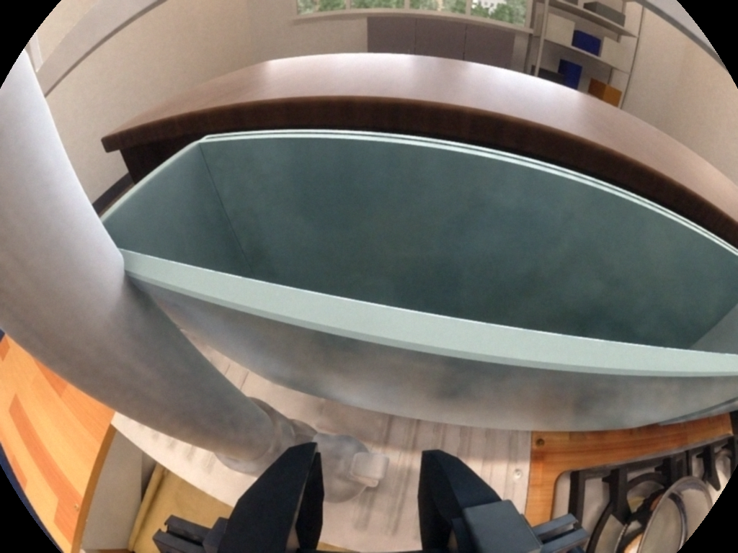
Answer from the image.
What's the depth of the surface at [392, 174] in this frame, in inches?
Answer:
About 2.7 in
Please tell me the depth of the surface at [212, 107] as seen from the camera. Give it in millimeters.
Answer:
About 190 mm
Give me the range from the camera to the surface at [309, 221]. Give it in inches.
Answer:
About 3.4 in
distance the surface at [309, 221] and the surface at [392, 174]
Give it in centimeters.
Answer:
About 3.1 cm
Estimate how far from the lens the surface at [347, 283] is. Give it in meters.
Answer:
About 0.104 m
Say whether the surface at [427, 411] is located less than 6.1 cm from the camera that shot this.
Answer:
No
